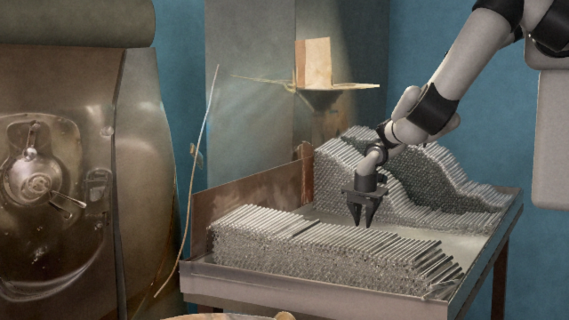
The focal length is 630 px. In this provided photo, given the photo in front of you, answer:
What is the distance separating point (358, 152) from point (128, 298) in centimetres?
82.9

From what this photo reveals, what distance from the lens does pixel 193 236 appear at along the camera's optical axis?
1.338 m

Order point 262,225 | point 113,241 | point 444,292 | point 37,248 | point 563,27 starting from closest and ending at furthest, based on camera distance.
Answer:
1. point 563,27
2. point 444,292
3. point 262,225
4. point 37,248
5. point 113,241

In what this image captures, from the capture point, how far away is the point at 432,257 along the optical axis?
1.256 metres

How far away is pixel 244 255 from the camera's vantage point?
134.7 centimetres

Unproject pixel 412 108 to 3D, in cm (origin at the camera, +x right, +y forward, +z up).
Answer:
(23.5, 115.5, 9.5)

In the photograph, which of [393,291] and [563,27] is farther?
[393,291]

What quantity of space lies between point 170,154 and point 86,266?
41.7 centimetres

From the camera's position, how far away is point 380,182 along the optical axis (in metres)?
1.587

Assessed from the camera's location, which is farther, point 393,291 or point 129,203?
point 129,203

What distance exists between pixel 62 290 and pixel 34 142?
439 millimetres

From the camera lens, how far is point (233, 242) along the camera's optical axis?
1361mm

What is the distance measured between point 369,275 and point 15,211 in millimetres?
1011

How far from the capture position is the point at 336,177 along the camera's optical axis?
185.1 centimetres

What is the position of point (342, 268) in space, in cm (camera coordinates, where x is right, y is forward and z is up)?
(11.6, 125.7, -21.6)

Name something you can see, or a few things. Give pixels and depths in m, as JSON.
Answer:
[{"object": "stray rods", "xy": [436, 288], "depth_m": 1.102}]

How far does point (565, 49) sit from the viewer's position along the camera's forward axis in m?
1.150

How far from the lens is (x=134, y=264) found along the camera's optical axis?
6.262ft
